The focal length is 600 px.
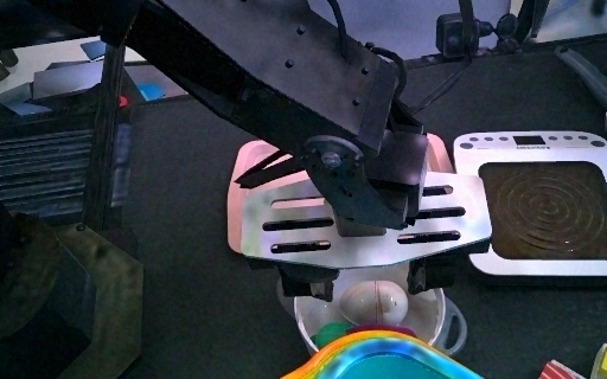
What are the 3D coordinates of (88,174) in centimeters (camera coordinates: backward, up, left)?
(-63.5, 1.6, 22.7)

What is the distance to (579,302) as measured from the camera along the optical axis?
0.515 m

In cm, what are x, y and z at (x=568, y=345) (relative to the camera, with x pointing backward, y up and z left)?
(-49.1, -12.7, -21.6)

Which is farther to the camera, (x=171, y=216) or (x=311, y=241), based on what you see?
(x=171, y=216)

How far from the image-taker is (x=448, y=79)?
32.3cm

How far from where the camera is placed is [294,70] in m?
0.237

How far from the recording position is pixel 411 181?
0.935ft

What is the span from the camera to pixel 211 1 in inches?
8.95

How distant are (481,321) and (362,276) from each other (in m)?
0.108

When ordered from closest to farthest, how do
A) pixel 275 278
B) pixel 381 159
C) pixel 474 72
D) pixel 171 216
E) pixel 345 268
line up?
pixel 381 159, pixel 345 268, pixel 275 278, pixel 171 216, pixel 474 72

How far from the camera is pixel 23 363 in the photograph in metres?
0.423

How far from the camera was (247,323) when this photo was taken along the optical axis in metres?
0.526

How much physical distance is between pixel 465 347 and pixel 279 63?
0.348m

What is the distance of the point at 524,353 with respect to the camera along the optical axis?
489 millimetres

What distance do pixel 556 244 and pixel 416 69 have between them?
304 millimetres

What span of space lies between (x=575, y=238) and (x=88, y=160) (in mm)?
507

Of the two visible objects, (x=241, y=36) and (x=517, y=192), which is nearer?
(x=241, y=36)

